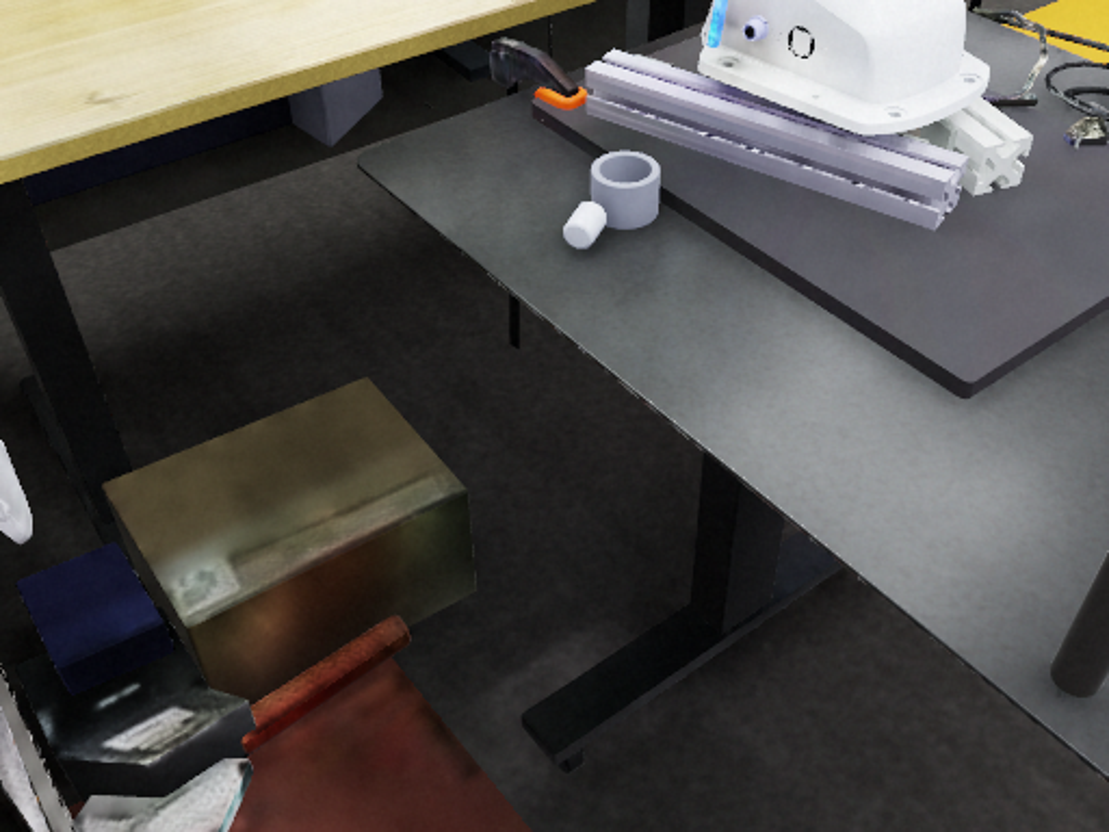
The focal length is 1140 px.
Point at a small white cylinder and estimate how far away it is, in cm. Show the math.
Pixel: (583, 232)
Edge pixels: (571, 244), (597, 205)
Size in the image = sqrt((597 - 571)^2 + (244 - 205)^2) = 47 px
True size: about 3.4 cm
Distance from the camera = focal length * true size / size in the image = 1140 * 3.4 / 47 = 82.5 cm
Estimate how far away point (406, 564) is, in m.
1.361
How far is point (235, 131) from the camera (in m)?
2.282
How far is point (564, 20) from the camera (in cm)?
270.0
